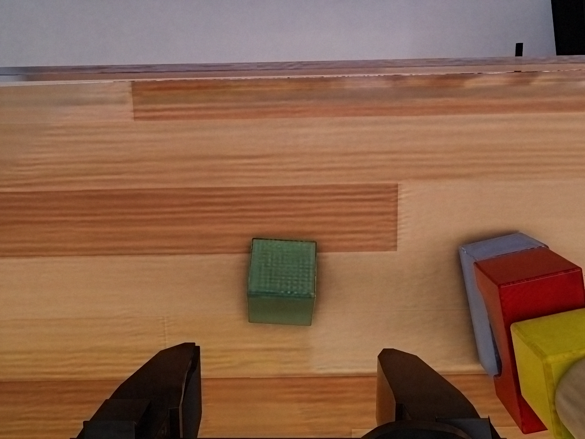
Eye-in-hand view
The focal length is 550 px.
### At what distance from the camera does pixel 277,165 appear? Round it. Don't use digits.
Twenty-four centimetres

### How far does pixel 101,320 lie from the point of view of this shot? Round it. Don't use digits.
Twenty-six centimetres

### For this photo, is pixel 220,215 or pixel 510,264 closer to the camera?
Pixel 510,264

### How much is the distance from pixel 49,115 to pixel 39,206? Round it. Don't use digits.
Four centimetres

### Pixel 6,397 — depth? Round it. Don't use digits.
Twenty-six centimetres

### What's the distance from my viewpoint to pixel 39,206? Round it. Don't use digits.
Twenty-five centimetres

